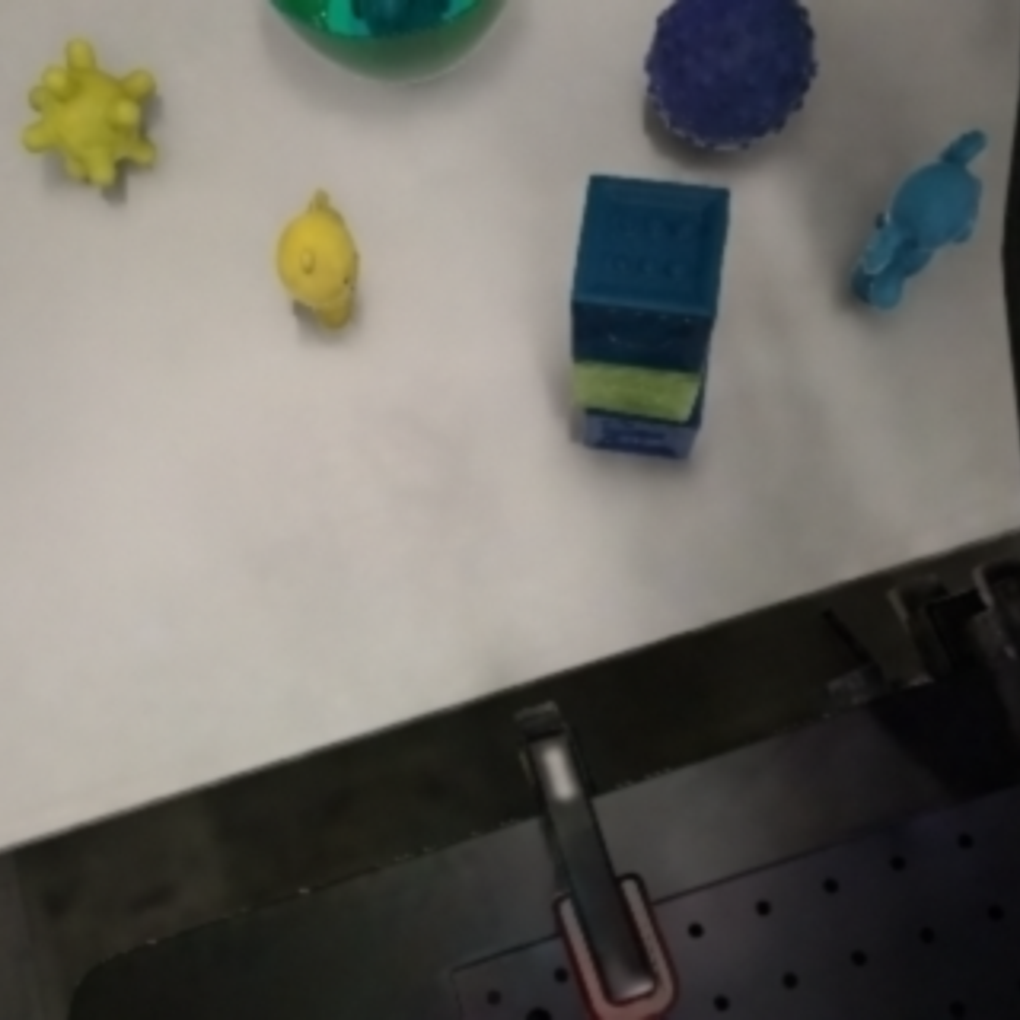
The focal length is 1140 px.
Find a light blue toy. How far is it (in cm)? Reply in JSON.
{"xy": [948, 192], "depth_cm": 50.2}
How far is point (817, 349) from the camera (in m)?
0.583
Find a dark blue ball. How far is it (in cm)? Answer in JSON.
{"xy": [747, 97], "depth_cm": 54.9}
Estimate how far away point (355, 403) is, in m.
0.598
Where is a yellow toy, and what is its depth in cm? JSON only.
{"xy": [307, 269], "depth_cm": 53.1}
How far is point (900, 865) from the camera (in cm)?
40.7
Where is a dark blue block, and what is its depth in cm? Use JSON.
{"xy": [645, 272], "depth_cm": 42.9}
